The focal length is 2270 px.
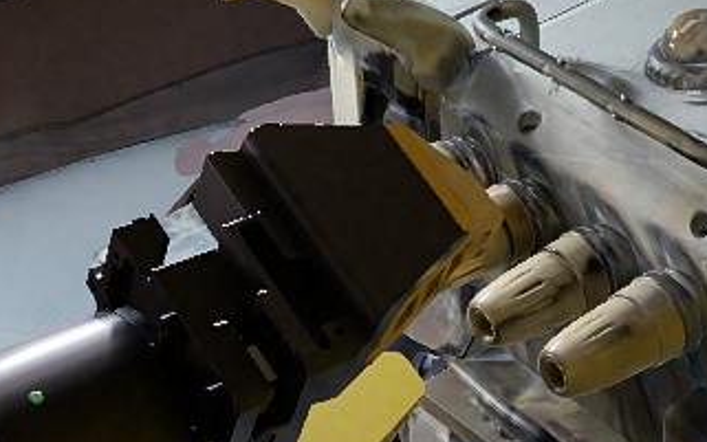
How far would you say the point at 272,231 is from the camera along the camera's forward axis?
53.3cm

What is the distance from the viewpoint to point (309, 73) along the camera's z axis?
40.14 inches

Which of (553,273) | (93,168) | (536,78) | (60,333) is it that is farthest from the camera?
(93,168)

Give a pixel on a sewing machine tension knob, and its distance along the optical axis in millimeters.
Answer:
[534, 306], 588 millimeters

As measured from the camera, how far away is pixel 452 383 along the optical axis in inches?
26.43

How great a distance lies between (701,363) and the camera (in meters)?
0.596

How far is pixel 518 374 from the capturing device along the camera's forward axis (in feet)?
2.204

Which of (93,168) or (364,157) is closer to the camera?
(364,157)

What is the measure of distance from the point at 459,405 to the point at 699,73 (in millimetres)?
120

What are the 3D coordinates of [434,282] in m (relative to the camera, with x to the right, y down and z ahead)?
(0.020, 0.015, 0.554)

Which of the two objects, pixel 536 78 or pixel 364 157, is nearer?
pixel 364 157

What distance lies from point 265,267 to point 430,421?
161 mm

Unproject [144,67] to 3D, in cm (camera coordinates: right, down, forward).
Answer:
(-9.3, -6.9, 100.9)

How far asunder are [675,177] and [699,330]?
0.043 metres

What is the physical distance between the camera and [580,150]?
61.7 cm

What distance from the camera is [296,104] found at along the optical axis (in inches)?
33.72

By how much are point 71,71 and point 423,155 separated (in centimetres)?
47.6

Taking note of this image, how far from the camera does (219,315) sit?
0.526 meters
